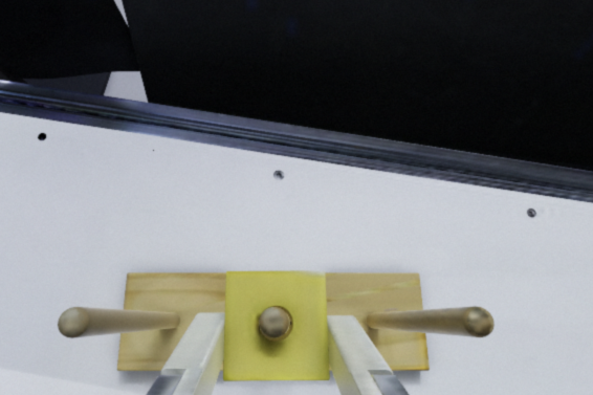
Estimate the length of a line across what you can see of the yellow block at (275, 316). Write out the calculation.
Physical size ≈ 5.1 cm
Edges: (275, 270), (276, 380)
Size in pixels = √((276 - 275)² + (380 - 270)²) = 110 px
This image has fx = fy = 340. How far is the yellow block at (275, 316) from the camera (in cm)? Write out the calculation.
Distance = focal length × physical size / size in pixels = 340 × 5.1 / 110 = 15.8 cm
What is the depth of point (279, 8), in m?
0.407
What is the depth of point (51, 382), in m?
0.318
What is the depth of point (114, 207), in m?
0.360
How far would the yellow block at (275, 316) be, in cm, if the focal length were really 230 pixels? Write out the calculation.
Distance = focal length × physical size / size in pixels = 230 × 5.1 / 110 = 10.7 cm
